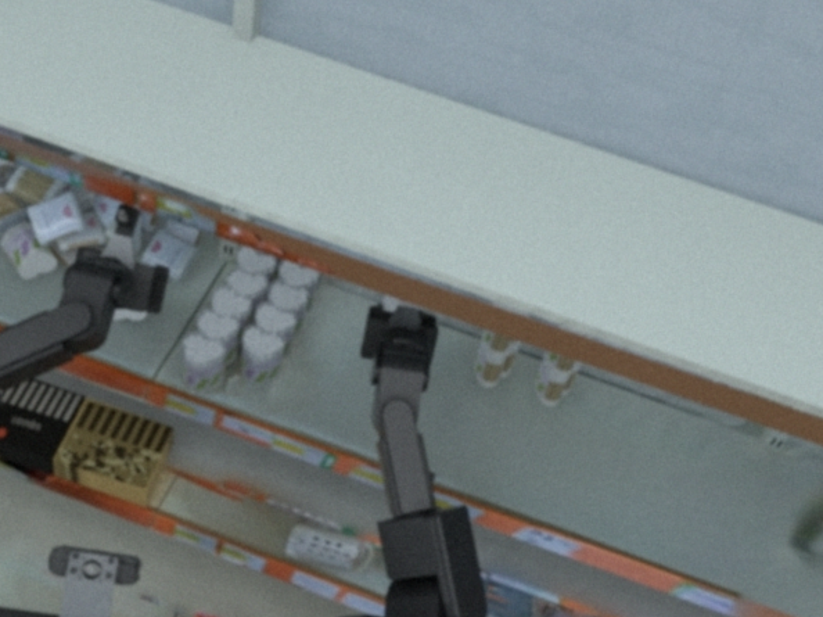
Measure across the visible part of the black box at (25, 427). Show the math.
Actual size ~ 15.0 cm
Endpoints: (13, 460), (44, 382)
Size in the image = sqrt((44 - 13)**2 + (460 - 382)**2) = 84 px
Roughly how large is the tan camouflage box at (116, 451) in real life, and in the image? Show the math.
Actual size ~ 17.5 cm
Endpoints: (66, 434), (163, 468)
Size in the image = sqrt((163 - 66)**2 + (468 - 434)**2) = 103 px
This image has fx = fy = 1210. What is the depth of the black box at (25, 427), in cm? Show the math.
Distance from the camera = focal length * actual size / size in the image = 1210 * 15.0 / 84 = 216.1 cm
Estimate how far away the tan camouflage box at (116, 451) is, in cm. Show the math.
Distance from the camera = focal length * actual size / size in the image = 1210 * 17.5 / 103 = 205.6 cm
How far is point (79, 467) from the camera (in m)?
2.05
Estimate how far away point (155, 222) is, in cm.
193.6
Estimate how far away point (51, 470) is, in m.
2.08
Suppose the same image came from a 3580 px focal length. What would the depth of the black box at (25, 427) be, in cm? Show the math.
Distance from the camera = focal length * actual size / size in the image = 3580 * 15.0 / 84 = 639.3 cm
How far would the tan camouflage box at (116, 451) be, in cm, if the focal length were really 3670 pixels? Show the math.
Distance from the camera = focal length * actual size / size in the image = 3670 * 17.5 / 103 = 623.5 cm
